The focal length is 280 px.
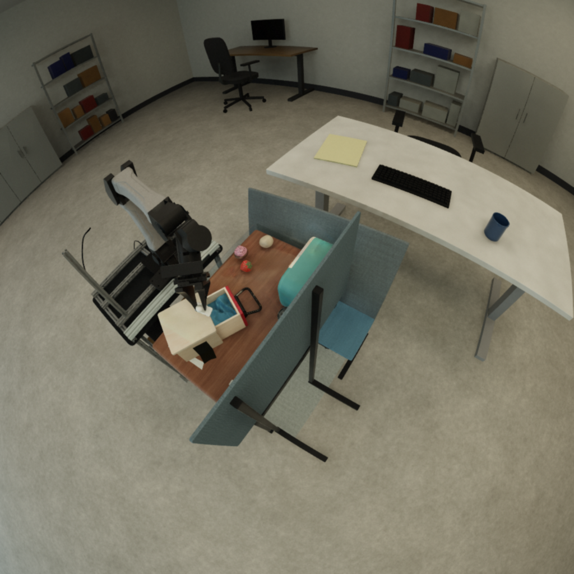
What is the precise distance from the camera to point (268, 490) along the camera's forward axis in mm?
1104

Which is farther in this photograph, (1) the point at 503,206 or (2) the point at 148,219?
(1) the point at 503,206

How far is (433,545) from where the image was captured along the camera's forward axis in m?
0.845

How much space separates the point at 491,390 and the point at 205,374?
1.539m

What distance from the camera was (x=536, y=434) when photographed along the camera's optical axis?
3.440ft

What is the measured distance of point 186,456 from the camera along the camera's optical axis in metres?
1.203

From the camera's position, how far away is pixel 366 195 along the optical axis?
42.48 inches

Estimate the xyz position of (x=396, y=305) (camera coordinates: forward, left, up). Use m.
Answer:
(1.603, -0.654, -0.109)

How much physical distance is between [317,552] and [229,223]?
7.077ft

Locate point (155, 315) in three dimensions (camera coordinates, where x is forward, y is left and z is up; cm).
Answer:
(94.3, 47.7, -10.3)

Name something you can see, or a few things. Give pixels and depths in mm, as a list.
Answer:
- wooden drawer (230, 325): 809 mm
- mug (497, 223): 852 mm
- computer keyboard (398, 182): 1093 mm

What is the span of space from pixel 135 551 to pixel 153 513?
30.2cm

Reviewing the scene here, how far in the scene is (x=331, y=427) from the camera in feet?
4.137

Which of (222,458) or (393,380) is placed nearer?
(222,458)

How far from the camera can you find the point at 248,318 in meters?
0.880

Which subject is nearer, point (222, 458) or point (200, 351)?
point (200, 351)

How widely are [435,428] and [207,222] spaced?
2.057m

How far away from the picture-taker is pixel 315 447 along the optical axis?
1.214m
